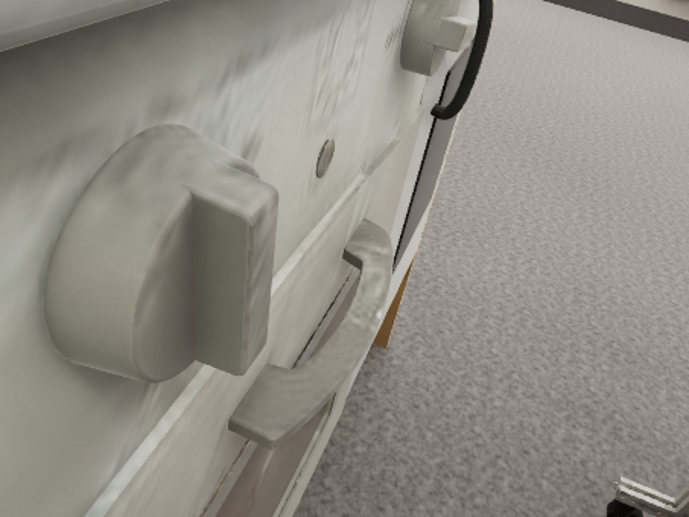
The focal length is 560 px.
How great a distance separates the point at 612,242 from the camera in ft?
3.979

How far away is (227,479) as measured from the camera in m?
0.195

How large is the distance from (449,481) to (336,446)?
0.488ft

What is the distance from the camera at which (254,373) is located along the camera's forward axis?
0.183 metres

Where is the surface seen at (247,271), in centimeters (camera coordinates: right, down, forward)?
(-1.4, 0.2, 8.4)

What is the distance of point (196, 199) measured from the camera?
3.09 inches

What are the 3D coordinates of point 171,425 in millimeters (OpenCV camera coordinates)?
(-40, 38, 132)

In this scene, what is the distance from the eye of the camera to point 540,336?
0.945m

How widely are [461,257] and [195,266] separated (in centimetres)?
102.3

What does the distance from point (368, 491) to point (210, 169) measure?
2.219ft

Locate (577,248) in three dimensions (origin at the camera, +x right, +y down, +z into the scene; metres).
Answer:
(0.495, -0.021, 1.171)

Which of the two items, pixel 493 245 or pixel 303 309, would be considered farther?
pixel 493 245

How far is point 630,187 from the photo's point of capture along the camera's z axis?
143.4 centimetres

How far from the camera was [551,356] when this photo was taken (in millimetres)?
913

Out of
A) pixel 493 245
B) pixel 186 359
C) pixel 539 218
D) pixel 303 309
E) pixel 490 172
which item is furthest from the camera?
pixel 490 172

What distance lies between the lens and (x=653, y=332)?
3.289 ft

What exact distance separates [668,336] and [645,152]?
0.840 m

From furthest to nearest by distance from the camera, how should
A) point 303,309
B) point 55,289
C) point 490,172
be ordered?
point 490,172
point 303,309
point 55,289

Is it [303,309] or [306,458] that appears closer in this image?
[303,309]

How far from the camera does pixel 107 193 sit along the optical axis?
76 mm

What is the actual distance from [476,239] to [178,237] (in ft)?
3.597

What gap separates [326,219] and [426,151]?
0.795ft

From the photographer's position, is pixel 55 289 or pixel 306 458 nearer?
pixel 55 289
